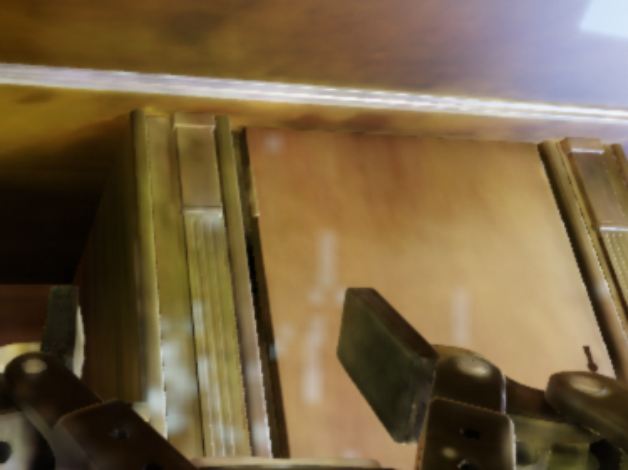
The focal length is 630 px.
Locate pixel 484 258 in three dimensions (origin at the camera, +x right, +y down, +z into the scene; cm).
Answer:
(6.7, 1.1, 31.9)

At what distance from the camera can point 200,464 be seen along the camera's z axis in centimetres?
9.8

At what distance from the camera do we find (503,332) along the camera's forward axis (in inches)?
12.06

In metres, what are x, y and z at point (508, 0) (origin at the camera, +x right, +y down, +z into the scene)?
(0.062, -0.083, 0.259)

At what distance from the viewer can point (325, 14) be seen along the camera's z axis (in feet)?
0.791

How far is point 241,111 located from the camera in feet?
0.925

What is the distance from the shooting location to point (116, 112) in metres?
0.262

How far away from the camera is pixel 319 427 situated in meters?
0.250

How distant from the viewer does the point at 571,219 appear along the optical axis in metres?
0.350

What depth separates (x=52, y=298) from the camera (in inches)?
5.58

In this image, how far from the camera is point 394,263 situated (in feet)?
0.972

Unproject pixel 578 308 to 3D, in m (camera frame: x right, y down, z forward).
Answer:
(0.105, 0.033, 0.329)
